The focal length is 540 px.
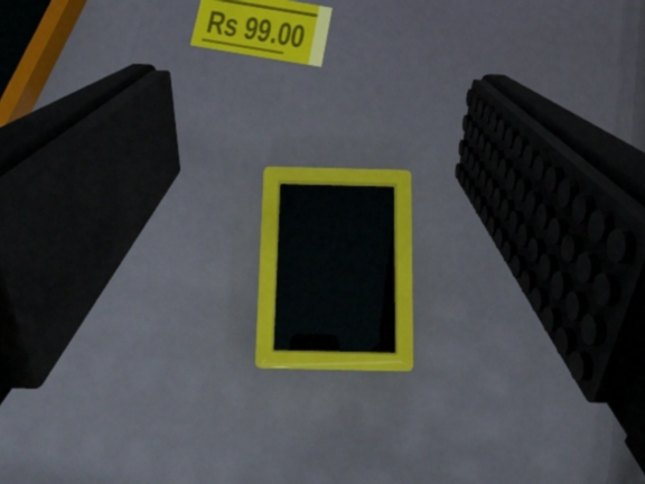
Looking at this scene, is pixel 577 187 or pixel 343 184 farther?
pixel 343 184

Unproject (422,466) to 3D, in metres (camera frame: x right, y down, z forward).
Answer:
(0.026, 0.058, 0.140)

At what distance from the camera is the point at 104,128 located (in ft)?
0.230

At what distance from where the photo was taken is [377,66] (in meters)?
0.161

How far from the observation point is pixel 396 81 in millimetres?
160

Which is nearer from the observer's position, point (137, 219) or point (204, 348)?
point (137, 219)

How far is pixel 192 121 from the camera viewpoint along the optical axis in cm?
15.7

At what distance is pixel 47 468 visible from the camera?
0.453 ft

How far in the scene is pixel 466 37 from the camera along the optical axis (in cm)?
16.3

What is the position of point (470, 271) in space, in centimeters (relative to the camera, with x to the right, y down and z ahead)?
(4.1, 0.8, 15.0)

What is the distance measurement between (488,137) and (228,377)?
92 millimetres

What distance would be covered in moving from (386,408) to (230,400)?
42 millimetres

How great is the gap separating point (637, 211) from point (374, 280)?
9.3 cm

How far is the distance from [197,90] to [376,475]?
119 mm

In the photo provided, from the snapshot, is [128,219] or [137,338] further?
[137,338]

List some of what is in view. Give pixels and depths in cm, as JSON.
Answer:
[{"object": "yellow mirror", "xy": [364, 269], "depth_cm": 14.1}]

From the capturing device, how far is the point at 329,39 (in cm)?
16.2

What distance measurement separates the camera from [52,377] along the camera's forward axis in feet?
0.468
